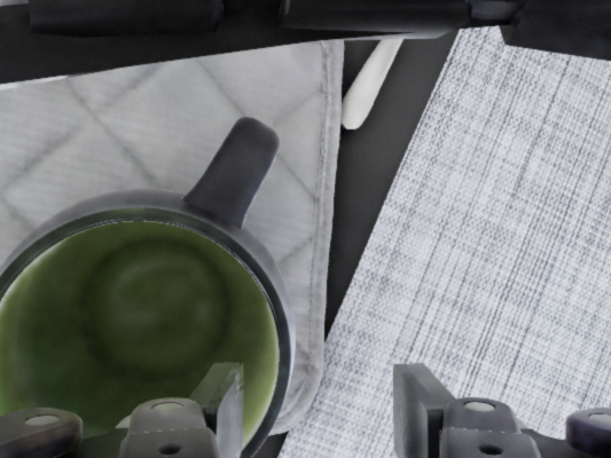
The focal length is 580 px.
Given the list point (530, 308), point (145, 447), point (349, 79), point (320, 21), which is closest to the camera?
point (320, 21)

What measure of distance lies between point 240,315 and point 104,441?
165mm

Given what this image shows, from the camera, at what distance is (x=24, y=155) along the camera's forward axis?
0.845 ft

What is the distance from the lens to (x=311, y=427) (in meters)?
0.293

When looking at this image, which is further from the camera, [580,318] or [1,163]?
[580,318]

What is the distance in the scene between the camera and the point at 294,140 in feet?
0.923

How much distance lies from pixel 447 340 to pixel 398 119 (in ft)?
0.393

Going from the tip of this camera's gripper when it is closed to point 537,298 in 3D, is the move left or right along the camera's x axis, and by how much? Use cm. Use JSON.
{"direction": "right", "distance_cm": 12.5}

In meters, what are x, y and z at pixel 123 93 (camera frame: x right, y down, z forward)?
(-0.084, -0.062, 0.267)

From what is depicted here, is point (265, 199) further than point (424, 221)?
No

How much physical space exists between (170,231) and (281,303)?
103 millimetres

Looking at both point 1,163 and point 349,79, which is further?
point 349,79

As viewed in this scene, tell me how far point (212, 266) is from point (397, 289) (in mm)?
98

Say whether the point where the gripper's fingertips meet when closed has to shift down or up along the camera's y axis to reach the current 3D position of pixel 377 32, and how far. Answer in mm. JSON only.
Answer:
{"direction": "up", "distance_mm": 58}

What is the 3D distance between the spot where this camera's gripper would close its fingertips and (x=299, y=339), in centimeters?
13.6

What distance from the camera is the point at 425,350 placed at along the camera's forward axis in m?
0.306

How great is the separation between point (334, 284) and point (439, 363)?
0.071 metres

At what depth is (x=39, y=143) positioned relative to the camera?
25.8cm

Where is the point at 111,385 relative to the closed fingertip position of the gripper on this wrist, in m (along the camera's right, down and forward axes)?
(-0.088, 0.025, 0.109)

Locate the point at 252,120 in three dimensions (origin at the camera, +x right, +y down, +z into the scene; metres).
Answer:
(-0.018, -0.038, 0.202)

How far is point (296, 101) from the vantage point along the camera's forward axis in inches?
11.13

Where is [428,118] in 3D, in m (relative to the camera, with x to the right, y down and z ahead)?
(0.065, -0.058, 0.306)

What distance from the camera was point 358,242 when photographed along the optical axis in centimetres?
30.0

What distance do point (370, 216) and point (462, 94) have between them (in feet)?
0.272

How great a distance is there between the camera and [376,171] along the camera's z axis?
0.302 m

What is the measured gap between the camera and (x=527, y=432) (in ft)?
0.338

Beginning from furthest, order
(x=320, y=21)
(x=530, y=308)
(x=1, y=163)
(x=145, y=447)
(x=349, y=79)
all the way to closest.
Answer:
1. (x=530, y=308)
2. (x=349, y=79)
3. (x=1, y=163)
4. (x=145, y=447)
5. (x=320, y=21)
